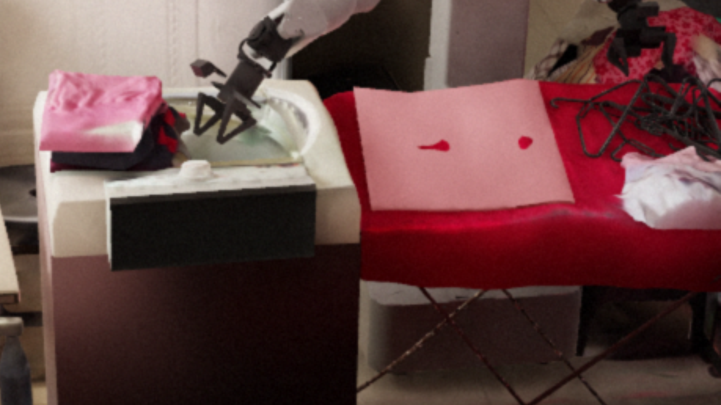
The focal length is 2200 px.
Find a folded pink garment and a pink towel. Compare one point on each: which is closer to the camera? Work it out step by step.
Folded pink garment: pixel (85, 120), depth ≈ 408.7 cm
Pink towel: pixel (483, 118), depth ≈ 453.6 cm
Comparison: 408.7 < 453.6
Closer: folded pink garment
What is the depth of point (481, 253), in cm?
422.4
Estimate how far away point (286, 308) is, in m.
4.200
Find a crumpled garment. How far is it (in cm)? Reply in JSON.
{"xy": [696, 182], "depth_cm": 419.2}
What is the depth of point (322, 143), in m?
4.227
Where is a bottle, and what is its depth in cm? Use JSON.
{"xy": [18, 379], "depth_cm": 486.1}
